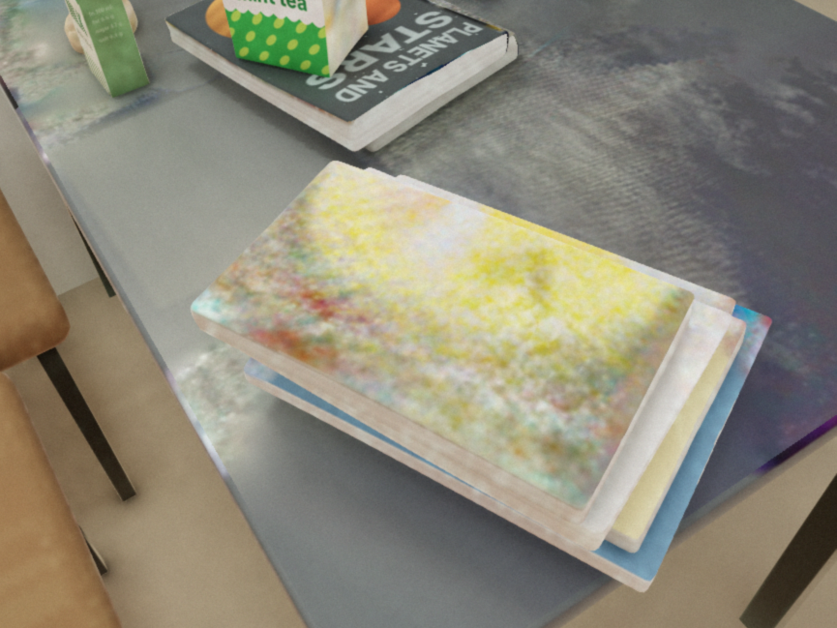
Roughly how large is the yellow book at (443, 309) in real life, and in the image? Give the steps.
Actual size ≈ 20.3 cm
Edge pixels: (273, 220), (641, 413)
Apparent size = √((641 - 273)² + (413 - 220)²) = 416 px
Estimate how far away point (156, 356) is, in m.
0.542
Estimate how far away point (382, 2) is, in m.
0.705
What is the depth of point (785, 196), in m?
0.581
